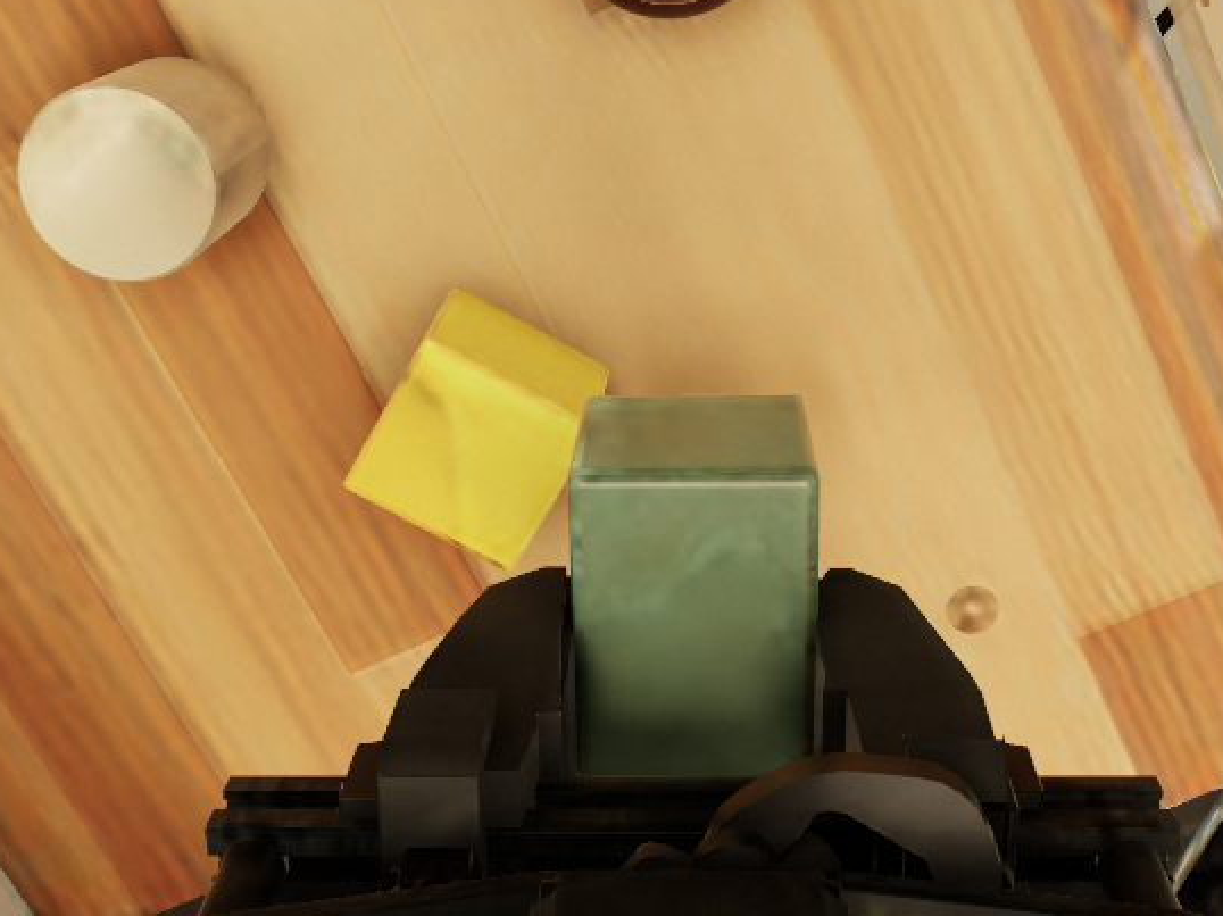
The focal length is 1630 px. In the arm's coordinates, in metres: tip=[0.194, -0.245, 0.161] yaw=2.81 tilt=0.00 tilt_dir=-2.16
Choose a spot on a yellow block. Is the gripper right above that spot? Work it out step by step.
Yellow block: at (469, 462)
Going straight down, the gripper lands at: (697, 456)
Error right in the picture: about -0.034 m
Error up in the picture: about 0.009 m
Picture right, in the arm's axes = (cos(yaw), sin(yaw)) = (cos(2.81), sin(2.81)) = (-0.946, 0.326)
Picture up, in the arm's axes = (-sin(yaw), cos(yaw)) = (-0.326, -0.946)
Move = error right * picture right + error up * picture up = -0.034 * (-0.946, 0.326) + 0.009 * (-0.326, -0.946) = (0.029, -0.020) m
New position = tip + move = (0.194, -0.245) + (0.029, -0.020) = (0.223, -0.265) m
Length of the move = sqrt(0.029^2 + (-0.020)^2) = 0.035 m
Lined up (within 0.02 m)? 0.035 >= 0.02, so no
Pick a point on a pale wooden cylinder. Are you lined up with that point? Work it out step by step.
Pale wooden cylinder: at (180, 180)
Going straight down, the gripper lands at: (697, 456)
Error right in the picture: about -0.073 m
Error up in the picture: about 0.053 m
Picture right, in the arm's axes = (cos(yaw), sin(yaw)) = (cos(2.81), sin(2.81)) = (-0.946, 0.326)
Picture up, in the arm's axes = (-sin(yaw), cos(yaw)) = (-0.326, -0.946)
Move = error right * picture right + error up * picture up = -0.073 * (-0.946, 0.326) + 0.053 * (-0.326, -0.946) = (0.052, -0.074) m
New position = tip + move = (0.194, -0.245) + (0.052, -0.074) = (0.246, -0.319) m
Length of the move = sqrt(0.052^2 + (-0.074)^2) = 0.090 m
Lined up (within 0.02 m)? 0.090 >= 0.02, so no
